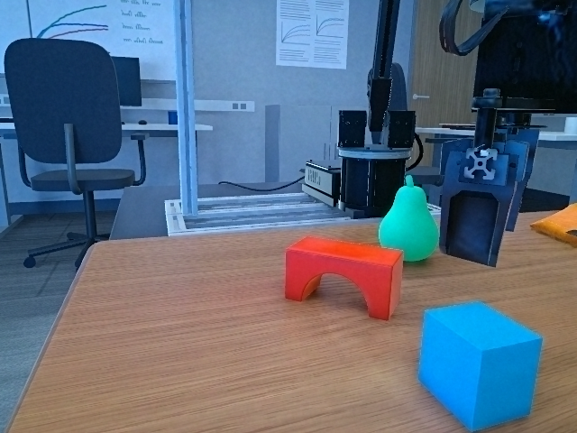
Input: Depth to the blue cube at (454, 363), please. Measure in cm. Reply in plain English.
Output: The blue cube at (454, 363) sits 14.2 cm from the camera.
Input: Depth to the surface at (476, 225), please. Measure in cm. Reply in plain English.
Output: The surface at (476, 225) sits 16.7 cm from the camera.
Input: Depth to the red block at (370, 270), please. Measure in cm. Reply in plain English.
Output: The red block at (370, 270) sits 20.9 cm from the camera.
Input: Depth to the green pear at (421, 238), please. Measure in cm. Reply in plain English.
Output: The green pear at (421, 238) sits 28.5 cm from the camera.
